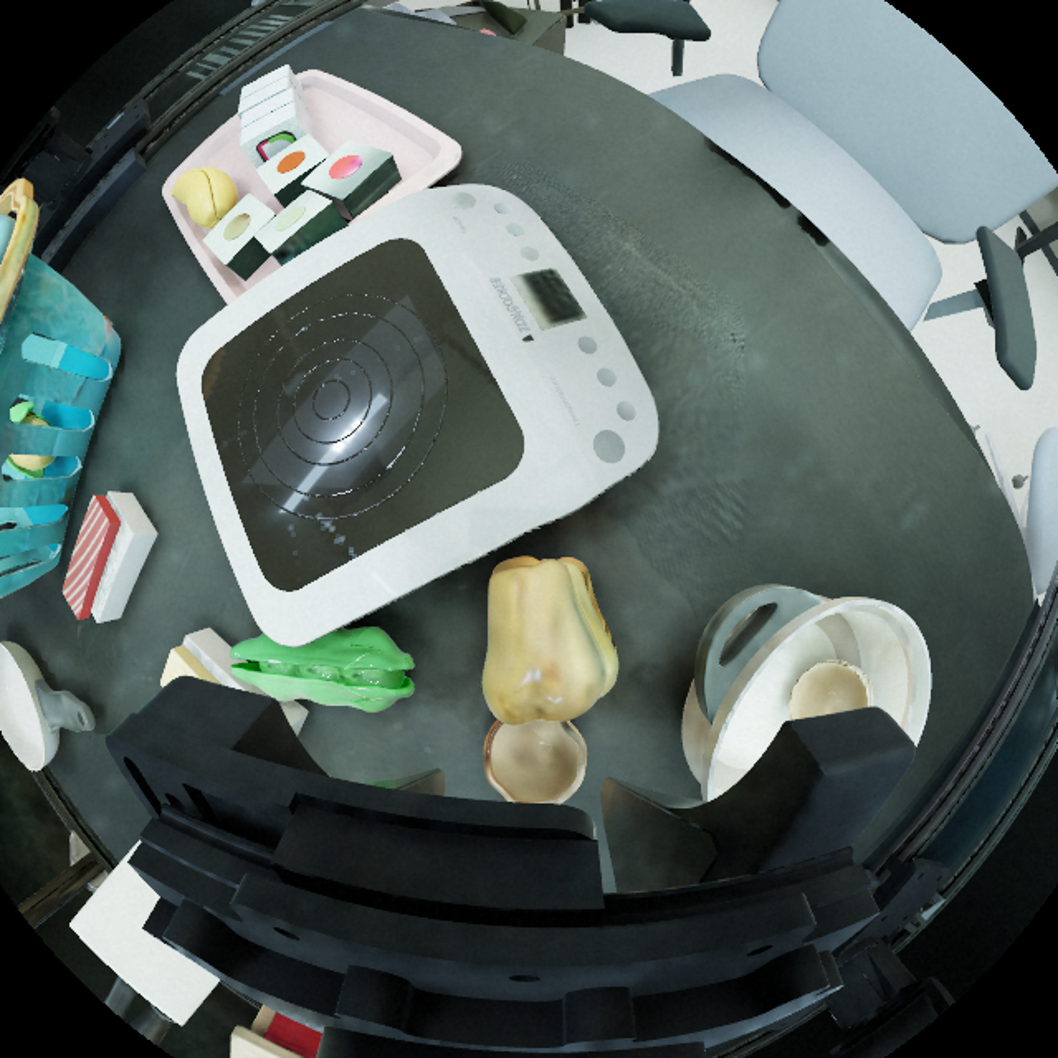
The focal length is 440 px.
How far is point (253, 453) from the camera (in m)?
0.148
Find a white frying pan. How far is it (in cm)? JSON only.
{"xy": [73, 710], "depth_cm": 16.3}
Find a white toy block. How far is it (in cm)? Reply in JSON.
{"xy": [263, 141], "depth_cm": 14.7}
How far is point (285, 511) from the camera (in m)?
0.148
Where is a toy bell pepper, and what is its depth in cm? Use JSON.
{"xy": [543, 678], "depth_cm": 13.3}
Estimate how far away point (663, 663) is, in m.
0.181
